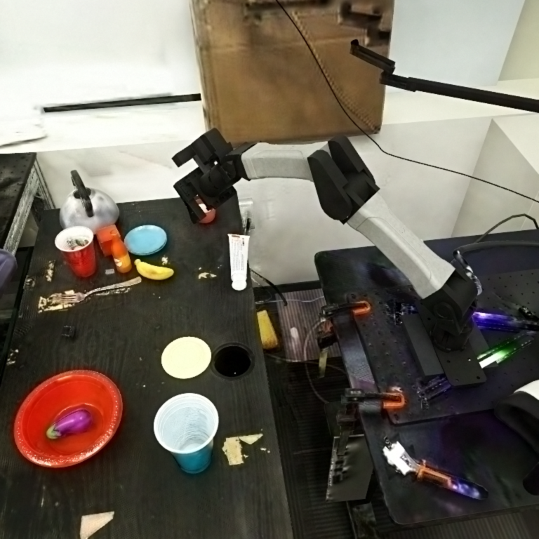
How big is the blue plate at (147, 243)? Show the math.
True span ≈ 9.9 cm
Opposite edges: (124, 239), (166, 239)
Span in the image = 166 − 124 = 42 px
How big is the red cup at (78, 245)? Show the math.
True span ≈ 11.2 cm
Opposite edges: (66, 228), (95, 270)
Span in the image = √((95 − 66)² + (270 − 228)²) = 51 px
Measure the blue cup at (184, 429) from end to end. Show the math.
True span ≈ 12.0 cm
Opposite edges: (178, 464), (192, 393)
Span in the image = √((192 − 178)² + (464 − 393)²) = 72 px
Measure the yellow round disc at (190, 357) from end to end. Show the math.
True span ≈ 9.7 cm
Opposite edges: (161, 357), (211, 357)
Span in the image = 211 − 161 = 50 px
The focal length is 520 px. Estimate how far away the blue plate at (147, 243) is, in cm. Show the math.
Distance from the camera = focal length × true span / span in the image = 520 × 9.9 / 42 = 122.6 cm
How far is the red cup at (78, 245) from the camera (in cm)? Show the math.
Distance from the camera = focal length × true span / span in the image = 520 × 11.2 / 51 = 114.2 cm
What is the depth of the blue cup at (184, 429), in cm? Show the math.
Distance from the camera = focal length × true span / span in the image = 520 × 12.0 / 72 = 86.7 cm
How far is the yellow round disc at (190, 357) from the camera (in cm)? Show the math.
Distance from the camera = focal length × true span / span in the image = 520 × 9.7 / 50 = 100.9 cm
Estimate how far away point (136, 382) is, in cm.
97.7
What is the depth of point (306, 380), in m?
1.836
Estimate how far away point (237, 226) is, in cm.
127.8
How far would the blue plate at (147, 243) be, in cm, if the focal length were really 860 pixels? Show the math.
Distance from the camera = focal length × true span / span in the image = 860 × 9.9 / 42 = 202.7 cm
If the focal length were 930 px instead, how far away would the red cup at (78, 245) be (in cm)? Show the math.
Distance from the camera = focal length × true span / span in the image = 930 × 11.2 / 51 = 204.2 cm
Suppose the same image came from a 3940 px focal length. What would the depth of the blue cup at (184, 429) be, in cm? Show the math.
Distance from the camera = focal length × true span / span in the image = 3940 × 12.0 / 72 = 656.7 cm
